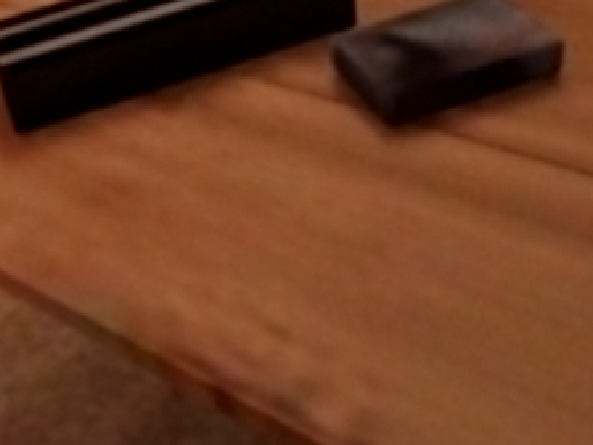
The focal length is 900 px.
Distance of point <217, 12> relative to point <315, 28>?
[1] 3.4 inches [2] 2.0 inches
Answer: 2
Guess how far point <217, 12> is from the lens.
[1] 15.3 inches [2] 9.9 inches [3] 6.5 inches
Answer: 1
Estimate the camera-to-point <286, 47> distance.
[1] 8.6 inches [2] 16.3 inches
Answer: 2
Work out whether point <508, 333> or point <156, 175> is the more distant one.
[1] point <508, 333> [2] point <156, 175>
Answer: 2
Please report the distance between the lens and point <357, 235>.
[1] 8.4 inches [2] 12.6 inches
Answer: 2
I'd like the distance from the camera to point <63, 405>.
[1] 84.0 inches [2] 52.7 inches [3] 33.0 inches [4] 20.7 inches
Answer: 3
